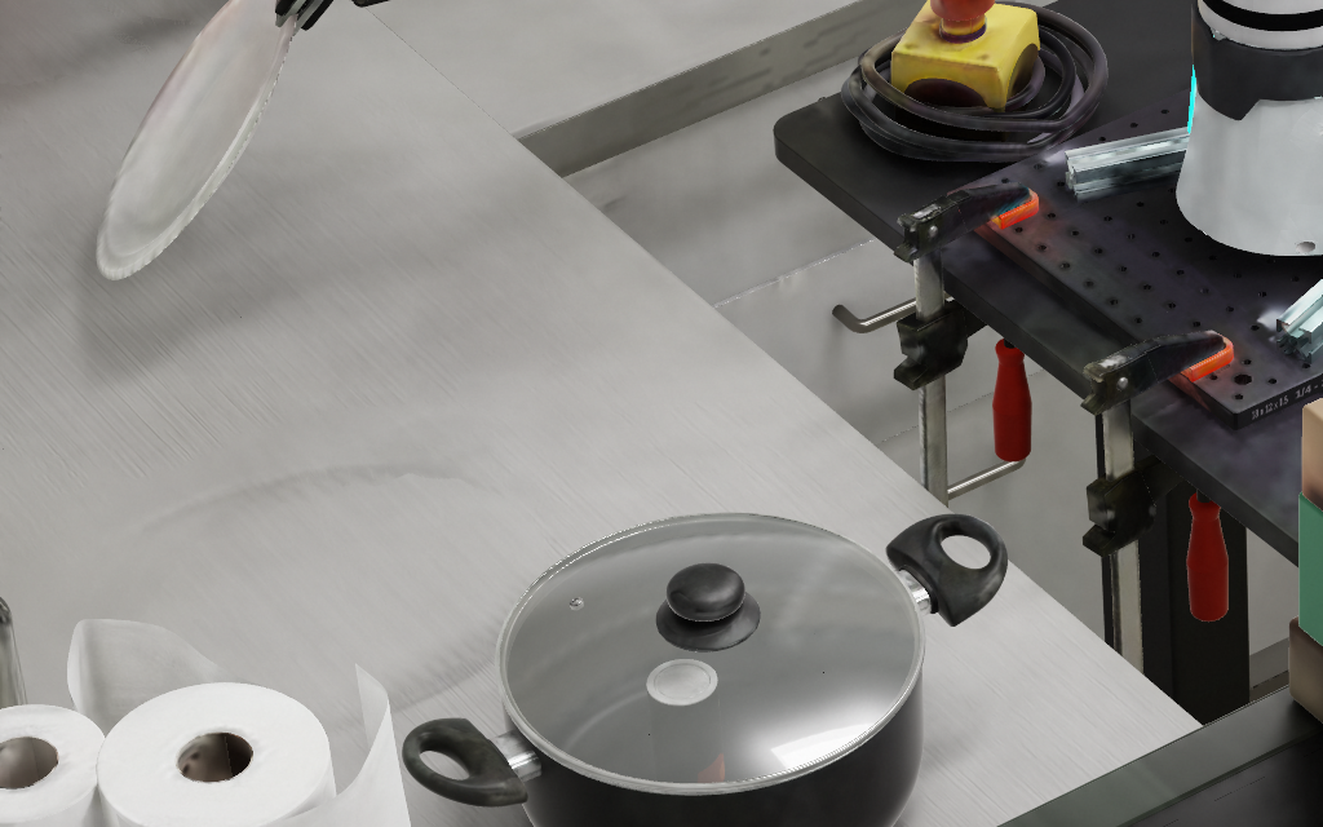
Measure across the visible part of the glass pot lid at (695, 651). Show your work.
True size ≈ 24.6 cm
Edge pixels: (495, 651), (924, 651)
Size in pixels = 924 - 495 = 429 px
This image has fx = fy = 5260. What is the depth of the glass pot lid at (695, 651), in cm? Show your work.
Depth = focal length * true size / size in pixels = 5260 * 24.6 / 429 = 301.6 cm
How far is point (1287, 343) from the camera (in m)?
3.193
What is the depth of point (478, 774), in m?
2.928
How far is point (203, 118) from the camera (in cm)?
350.4
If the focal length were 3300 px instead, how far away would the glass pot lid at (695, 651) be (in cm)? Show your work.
Depth = focal length * true size / size in pixels = 3300 * 24.6 / 429 = 189.2 cm
